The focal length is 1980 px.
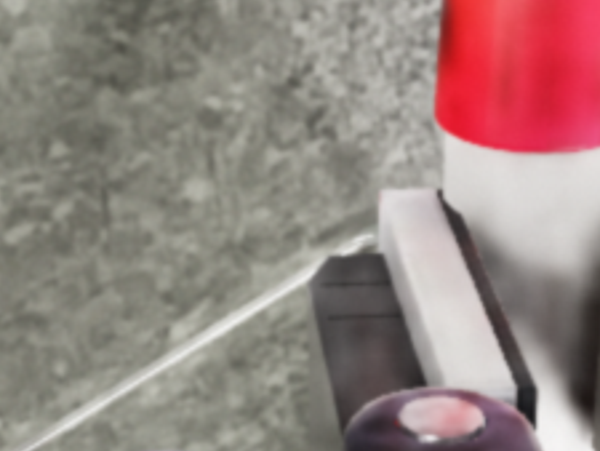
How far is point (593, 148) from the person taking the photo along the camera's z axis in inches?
6.11

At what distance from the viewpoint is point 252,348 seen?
1035 mm

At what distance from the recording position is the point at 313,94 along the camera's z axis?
99.4 cm

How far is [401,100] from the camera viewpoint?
1012mm

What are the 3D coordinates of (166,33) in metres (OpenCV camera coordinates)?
(-0.064, -0.092, 0.954)

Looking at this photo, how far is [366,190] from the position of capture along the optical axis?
1025 millimetres

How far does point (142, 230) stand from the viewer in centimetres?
98.8

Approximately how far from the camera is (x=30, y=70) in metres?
0.937

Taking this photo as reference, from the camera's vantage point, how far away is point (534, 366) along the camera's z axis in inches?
6.40

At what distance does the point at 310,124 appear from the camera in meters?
0.999

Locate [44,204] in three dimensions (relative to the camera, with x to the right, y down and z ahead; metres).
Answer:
(-0.125, -0.011, 0.964)
